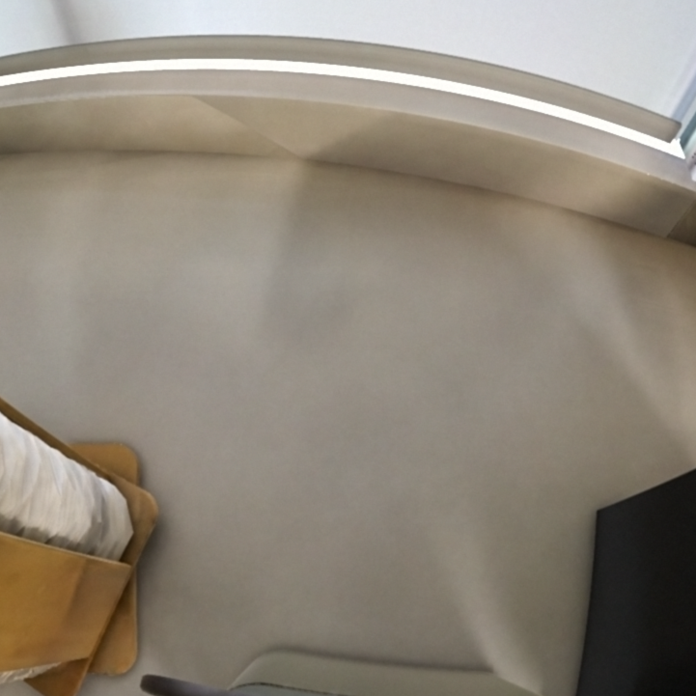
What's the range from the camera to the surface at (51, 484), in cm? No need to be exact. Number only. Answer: 27
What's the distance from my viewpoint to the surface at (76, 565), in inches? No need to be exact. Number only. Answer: 11
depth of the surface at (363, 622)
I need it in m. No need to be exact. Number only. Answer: 0.40
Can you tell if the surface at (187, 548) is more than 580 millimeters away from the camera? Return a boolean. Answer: False
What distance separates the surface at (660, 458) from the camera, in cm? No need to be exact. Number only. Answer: 48
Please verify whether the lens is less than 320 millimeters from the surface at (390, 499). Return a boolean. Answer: False
